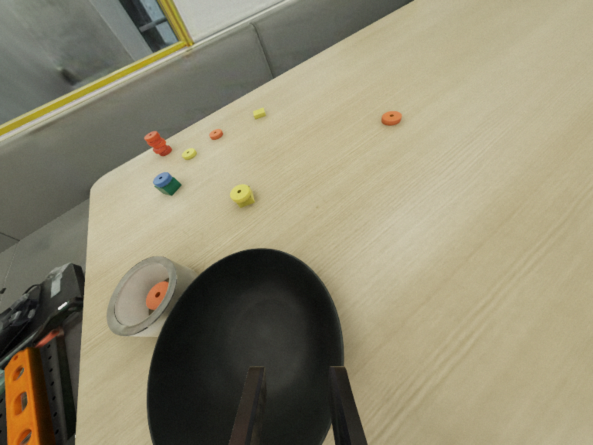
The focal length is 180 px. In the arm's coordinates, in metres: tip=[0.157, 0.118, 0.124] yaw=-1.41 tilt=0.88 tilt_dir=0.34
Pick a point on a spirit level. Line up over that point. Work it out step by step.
Spirit level: at (39, 430)
Where the gripper would land: (321, 358)
Gap right in the picture ≈ -0.402 m
Gap up in the picture ≈ -0.087 m
Picture right, in the arm's axes = (cos(yaw), sin(yaw)) = (cos(-1.41), sin(-1.41)) = (0.160, -0.987)
Picture up, in the arm's axes = (-sin(yaw), cos(yaw)) = (0.987, 0.160)
Move = gap right × picture right + gap up × picture up = -0.402 × (0.160, -0.987) + (-0.087) × (0.987, 0.160) = (-0.150, 0.383) m
Goal = tip + move = (0.157, 0.118) + (-0.150, 0.383) = (0.007, 0.501) m
Length of the move = √((-0.150)² + 0.383²) = 0.411 m
Already lined up (within 0.02 m)? 0.411 ≥ 0.02, so no
